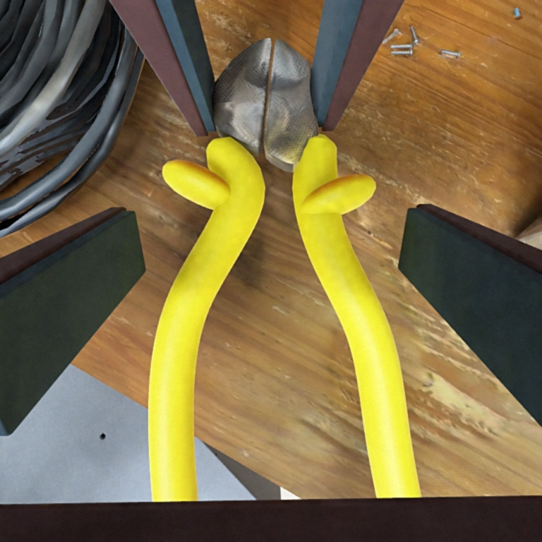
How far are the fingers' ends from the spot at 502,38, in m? 0.296 metres
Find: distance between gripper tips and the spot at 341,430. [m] 0.194 metres
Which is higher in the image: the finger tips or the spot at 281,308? the finger tips
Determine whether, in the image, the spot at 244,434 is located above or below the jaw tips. below
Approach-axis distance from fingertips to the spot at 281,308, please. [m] 0.106 metres
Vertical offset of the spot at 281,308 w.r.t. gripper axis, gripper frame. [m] down by 0.095 metres
